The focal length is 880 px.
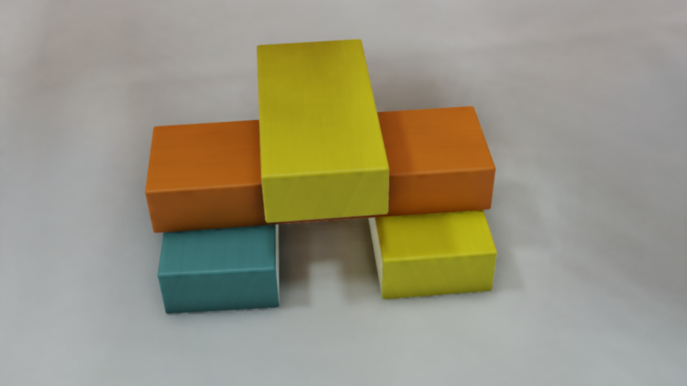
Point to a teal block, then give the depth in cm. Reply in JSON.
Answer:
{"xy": [191, 257], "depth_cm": 22.1}

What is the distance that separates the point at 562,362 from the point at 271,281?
0.074 meters

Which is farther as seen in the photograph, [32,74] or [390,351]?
[32,74]

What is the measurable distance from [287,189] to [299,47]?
56 millimetres

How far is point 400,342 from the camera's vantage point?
0.217 m

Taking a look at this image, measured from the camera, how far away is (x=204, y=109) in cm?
29.6

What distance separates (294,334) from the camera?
0.721ft

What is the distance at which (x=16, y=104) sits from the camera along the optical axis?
0.300 meters

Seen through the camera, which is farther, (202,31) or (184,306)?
(202,31)

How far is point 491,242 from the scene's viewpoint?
0.731ft

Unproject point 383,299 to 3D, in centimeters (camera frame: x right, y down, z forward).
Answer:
(1.0, 2.8, 22.8)

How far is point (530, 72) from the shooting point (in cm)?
31.1

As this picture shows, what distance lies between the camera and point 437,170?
223 mm

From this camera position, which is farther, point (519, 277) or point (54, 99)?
point (54, 99)

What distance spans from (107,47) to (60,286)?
0.124 m

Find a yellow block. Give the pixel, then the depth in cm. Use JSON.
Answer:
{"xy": [335, 120], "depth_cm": 21.5}

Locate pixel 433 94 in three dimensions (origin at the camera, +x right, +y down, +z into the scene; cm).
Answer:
(3.1, -3.4, 30.1)

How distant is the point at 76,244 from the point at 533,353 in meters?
0.128

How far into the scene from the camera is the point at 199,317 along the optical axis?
225mm
